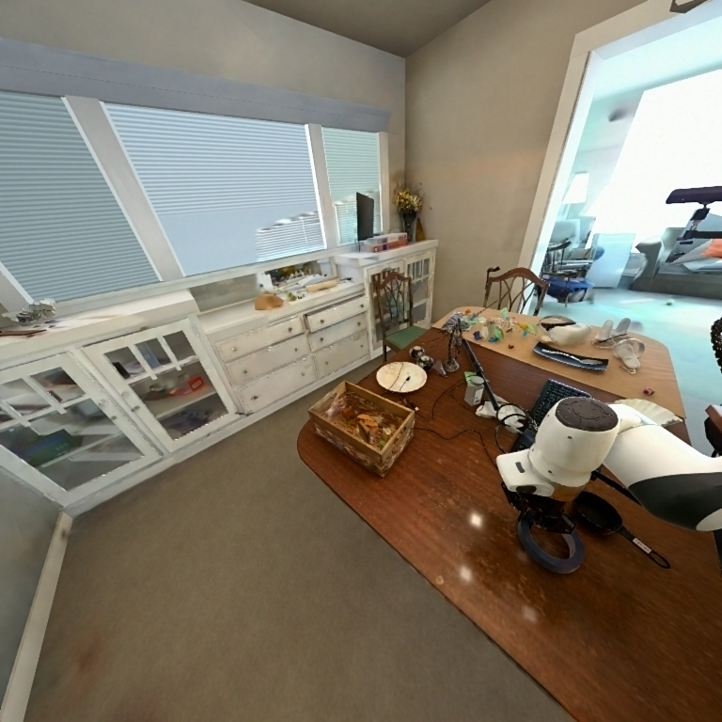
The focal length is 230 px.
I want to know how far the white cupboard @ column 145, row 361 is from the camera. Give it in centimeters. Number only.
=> 140.7
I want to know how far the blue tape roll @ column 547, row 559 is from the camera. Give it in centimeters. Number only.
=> 47.3
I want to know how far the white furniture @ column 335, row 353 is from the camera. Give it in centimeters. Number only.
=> 231.2
